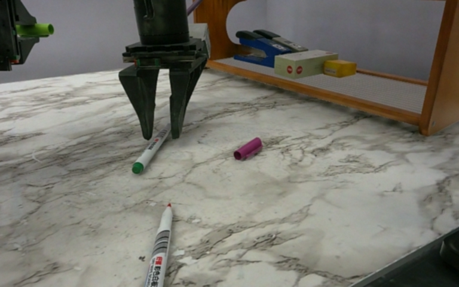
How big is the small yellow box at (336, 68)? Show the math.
Real size ~ 5.8 cm
Endpoints: (323, 66), (356, 71)
Size in pixels = sqrt((356 - 323)**2 + (71 - 66)**2) = 33 px
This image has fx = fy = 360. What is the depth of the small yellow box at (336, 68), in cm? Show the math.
Depth = focal length * real size / size in pixels = 360 * 5.8 / 33 = 63.3 cm
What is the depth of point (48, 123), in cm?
49.0
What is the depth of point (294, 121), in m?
0.483
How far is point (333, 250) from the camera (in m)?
0.251
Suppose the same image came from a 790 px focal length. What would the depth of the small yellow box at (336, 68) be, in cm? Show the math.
Depth = focal length * real size / size in pixels = 790 * 5.8 / 33 = 138.8 cm
